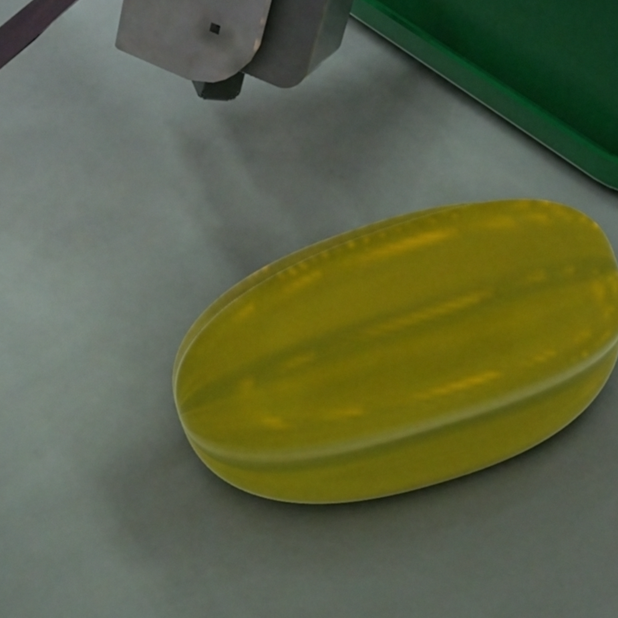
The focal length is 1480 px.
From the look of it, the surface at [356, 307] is 313 millimetres from the camera.
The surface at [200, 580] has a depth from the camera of 324 millimetres.
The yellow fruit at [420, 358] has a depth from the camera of 309 millimetres.
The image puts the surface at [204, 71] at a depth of 331 millimetres.
